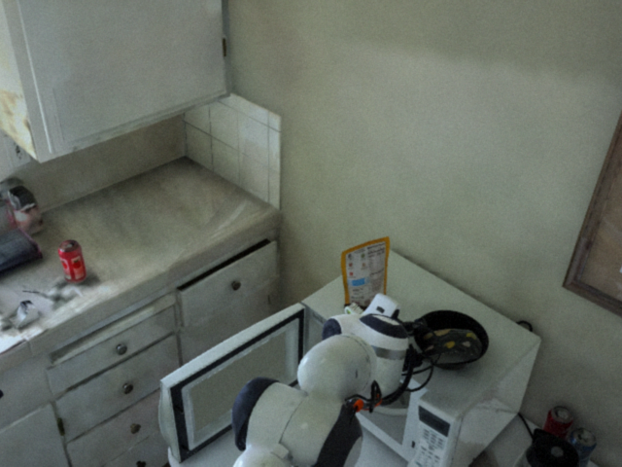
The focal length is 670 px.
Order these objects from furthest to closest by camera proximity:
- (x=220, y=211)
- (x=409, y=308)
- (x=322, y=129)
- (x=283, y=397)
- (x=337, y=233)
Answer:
(x=220, y=211)
(x=337, y=233)
(x=322, y=129)
(x=409, y=308)
(x=283, y=397)

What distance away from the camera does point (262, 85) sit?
84.04 inches

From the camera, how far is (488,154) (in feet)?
5.36

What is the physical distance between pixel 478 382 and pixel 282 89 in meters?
1.05

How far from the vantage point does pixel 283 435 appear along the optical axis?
1025 millimetres

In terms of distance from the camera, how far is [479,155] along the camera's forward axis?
1.65m

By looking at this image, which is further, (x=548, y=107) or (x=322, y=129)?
(x=322, y=129)

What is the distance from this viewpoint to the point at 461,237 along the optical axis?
180.5cm

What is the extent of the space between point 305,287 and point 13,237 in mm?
978

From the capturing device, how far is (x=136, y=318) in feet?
6.68

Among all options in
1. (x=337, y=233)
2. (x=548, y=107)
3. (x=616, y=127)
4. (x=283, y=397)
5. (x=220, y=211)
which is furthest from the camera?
(x=220, y=211)

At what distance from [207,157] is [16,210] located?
2.306ft

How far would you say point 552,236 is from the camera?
1.60m

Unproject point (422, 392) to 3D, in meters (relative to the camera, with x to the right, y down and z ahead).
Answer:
(0.263, 0.376, 1.589)

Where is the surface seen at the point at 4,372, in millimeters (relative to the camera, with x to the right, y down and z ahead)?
(-811, 367, 1795)

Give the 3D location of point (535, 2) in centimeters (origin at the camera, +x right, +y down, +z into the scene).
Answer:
(46.9, -48.1, 139.5)

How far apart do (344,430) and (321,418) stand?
0.130ft

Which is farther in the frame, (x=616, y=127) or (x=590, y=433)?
(x=590, y=433)

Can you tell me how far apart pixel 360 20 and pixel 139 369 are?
4.181 ft

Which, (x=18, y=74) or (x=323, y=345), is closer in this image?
(x=323, y=345)

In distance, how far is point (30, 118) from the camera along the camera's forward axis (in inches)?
70.98

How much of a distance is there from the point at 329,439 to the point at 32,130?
4.161ft

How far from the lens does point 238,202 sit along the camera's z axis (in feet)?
7.76
